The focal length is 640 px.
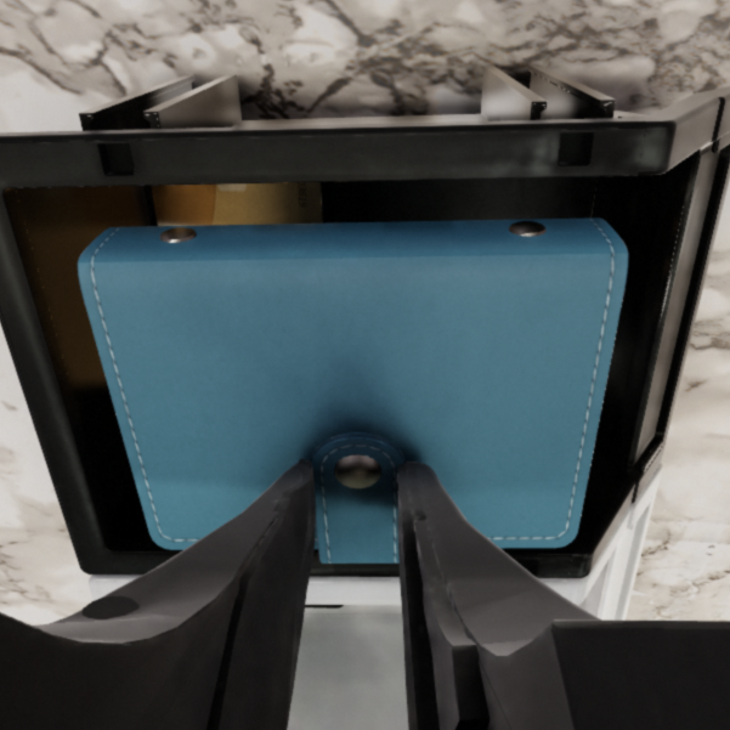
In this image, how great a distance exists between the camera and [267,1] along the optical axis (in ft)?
0.590

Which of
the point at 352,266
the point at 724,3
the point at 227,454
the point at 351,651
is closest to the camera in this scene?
the point at 352,266

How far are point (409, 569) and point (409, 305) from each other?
5.0cm

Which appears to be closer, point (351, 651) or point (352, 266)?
point (352, 266)

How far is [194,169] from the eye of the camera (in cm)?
12.6

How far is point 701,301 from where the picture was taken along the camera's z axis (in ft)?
0.726

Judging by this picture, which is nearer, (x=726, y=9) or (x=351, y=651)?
(x=726, y=9)

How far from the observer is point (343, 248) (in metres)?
0.123

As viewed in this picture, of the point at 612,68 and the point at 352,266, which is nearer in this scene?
the point at 352,266

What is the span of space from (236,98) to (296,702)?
0.761 feet

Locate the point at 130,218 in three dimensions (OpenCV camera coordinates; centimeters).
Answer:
(-7.1, -4.5, 19.4)

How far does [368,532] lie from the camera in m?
0.154

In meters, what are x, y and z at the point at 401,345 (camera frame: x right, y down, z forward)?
(0.007, -0.004, 0.130)

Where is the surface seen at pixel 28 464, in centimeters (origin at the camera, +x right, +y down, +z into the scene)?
(-14.0, 4.1, 27.0)

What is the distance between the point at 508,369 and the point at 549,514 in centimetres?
4.3

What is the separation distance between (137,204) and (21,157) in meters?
0.074

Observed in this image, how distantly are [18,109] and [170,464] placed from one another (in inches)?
5.11

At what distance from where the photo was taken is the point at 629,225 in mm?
191

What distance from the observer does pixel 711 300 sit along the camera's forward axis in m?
0.221

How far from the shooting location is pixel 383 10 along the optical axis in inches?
7.07

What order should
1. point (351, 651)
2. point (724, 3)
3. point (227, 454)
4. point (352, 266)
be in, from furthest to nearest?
point (351, 651) → point (724, 3) → point (227, 454) → point (352, 266)

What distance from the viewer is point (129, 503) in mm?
195
